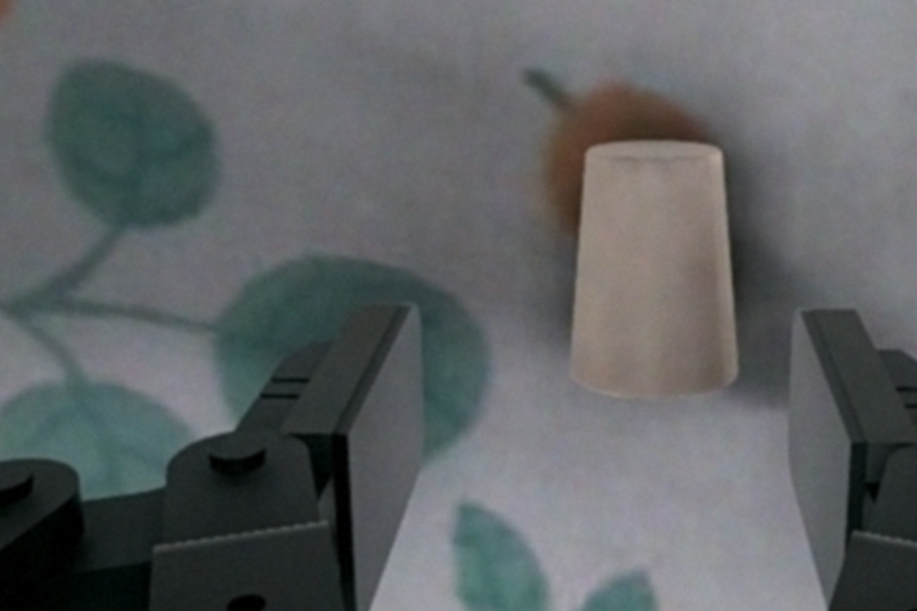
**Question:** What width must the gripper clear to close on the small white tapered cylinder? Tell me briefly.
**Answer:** Maybe 2 cm.

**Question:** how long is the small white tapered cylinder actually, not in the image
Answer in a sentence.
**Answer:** I'd put the small white tapered cylinder at 3 cm.

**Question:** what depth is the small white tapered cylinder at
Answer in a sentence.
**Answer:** It's 14 cm away.

